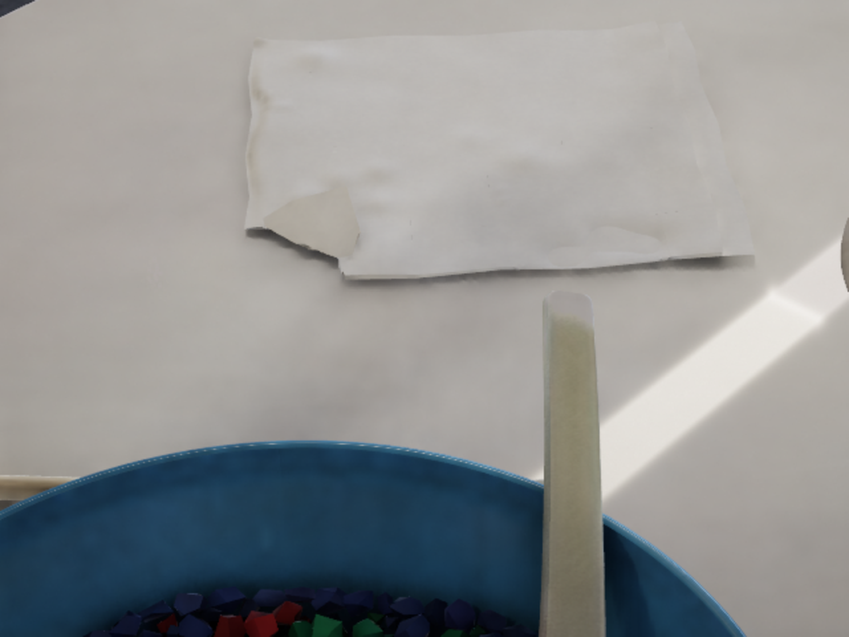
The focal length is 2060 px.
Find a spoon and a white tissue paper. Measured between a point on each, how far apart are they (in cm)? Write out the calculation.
Spoon: at (567, 510), depth ≈ 37.0 cm
White tissue paper: at (394, 113), depth ≈ 60.3 cm
Gap in the image plane ≈ 10.0 cm
Depth gap = 60.3 - 37.0 = 23.3 cm
Distance = √(gap in the image plane² + depth gap²) = √(10.0² + 23.3²) = 25.4 cm
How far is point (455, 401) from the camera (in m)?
0.50
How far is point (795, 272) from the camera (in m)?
0.54
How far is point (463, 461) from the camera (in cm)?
38.8
